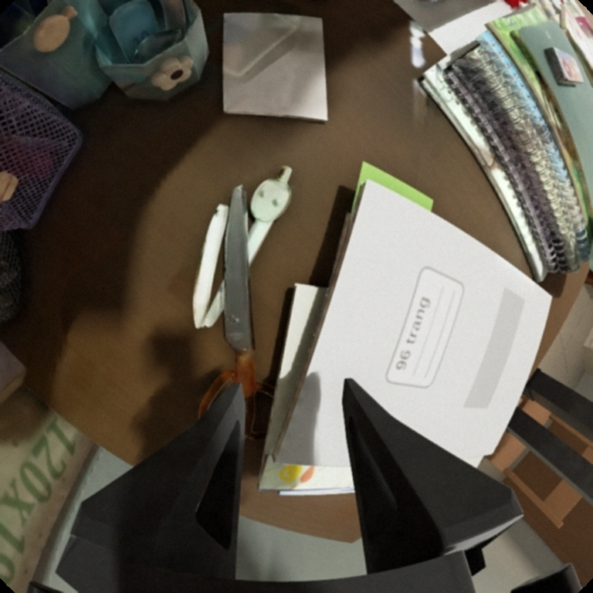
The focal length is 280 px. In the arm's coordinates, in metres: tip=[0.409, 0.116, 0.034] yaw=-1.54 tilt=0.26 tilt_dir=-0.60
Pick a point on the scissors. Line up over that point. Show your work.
Scissors: pixel (235, 298)
Going straight down, the gripper lands at: (274, 332)
Error right in the image ≈ -0.021 m
Error up in the image ≈ 0.025 m
Image right, in the arm's axes = (cos(yaw), sin(yaw)) = (cos(-1.54), sin(-1.54)) = (0.031, -1.000)
Image up, in the arm's axes = (-sin(yaw), cos(yaw)) = (1.000, 0.031)
Move = error right × image right + error up × image up = -0.021 × (0.031, -1.000) + 0.025 × (1.000, 0.031) = (0.024, 0.022) m
Target = tip + move = (0.409, 0.116) + (0.024, 0.022) = (0.433, 0.138) m
Distance to move = √(0.024² + 0.022²) = 0.033 m
Lined up before moving (within 0.02 m)? 0.033 ≥ 0.02, so no
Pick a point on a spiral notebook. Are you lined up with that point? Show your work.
Spiral notebook: pixel (484, 93)
Going straight down, the gripper lands at: (274, 332)
Error right in the image ≈ 0.145 m
Error up in the image ≈ 0.163 m
Image right, in the arm's axes = (cos(yaw), sin(yaw)) = (cos(-1.54), sin(-1.54)) = (0.031, -1.000)
Image up, in the arm's axes = (-sin(yaw), cos(yaw)) = (1.000, 0.031)
Move = error right × image right + error up × image up = 0.145 × (0.031, -1.000) + 0.163 × (1.000, 0.031) = (0.167, -0.140) m
Target = tip + move = (0.409, 0.116) + (0.167, -0.140) = (0.576, -0.024) m
Distance to move = √(0.167² + (-0.140)²) = 0.218 m
Lined up (within 0.02 m)? 0.218 ≥ 0.02, so no
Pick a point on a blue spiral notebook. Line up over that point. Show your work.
Blue spiral notebook: pixel (501, 62)
Going straight down, the gripper lands at: (274, 332)
Error right in the image ≈ 0.148 m
Error up in the image ≈ 0.182 m
Image right, in the arm's axes = (cos(yaw), sin(yaw)) = (cos(-1.54), sin(-1.54)) = (0.031, -1.000)
Image up, in the arm's axes = (-sin(yaw), cos(yaw)) = (1.000, 0.031)
Move = error right × image right + error up × image up = 0.148 × (0.031, -1.000) + 0.182 × (1.000, 0.031) = (0.187, -0.142) m
Target = tip + move = (0.409, 0.116) + (0.187, -0.142) = (0.596, -0.026) m
Distance to move = √(0.187² + (-0.142)²) = 0.235 m
Lined up before moving (within 0.02 m)? 0.235 ≥ 0.02, so no
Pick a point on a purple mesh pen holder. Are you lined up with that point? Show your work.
Purple mesh pen holder: pixel (38, 112)
Going straight down, the gripper lands at: (274, 332)
Error right in the image ≈ -0.116 m
Error up in the image ≈ 0.134 m
Image right, in the arm's axes = (cos(yaw), sin(yaw)) = (cos(-1.54), sin(-1.54)) = (0.031, -1.000)
Image up, in the arm's axes = (-sin(yaw), cos(yaw)) = (1.000, 0.031)
Move = error right × image right + error up × image up = -0.116 × (0.031, -1.000) + 0.134 × (1.000, 0.031) = (0.130, 0.120) m
Target = tip + move = (0.409, 0.116) + (0.130, 0.120) = (0.539, 0.236) m
Distance to move = √(0.130² + 0.120²) = 0.177 m
Lined up (within 0.02 m)? 0.177 ≥ 0.02, so no
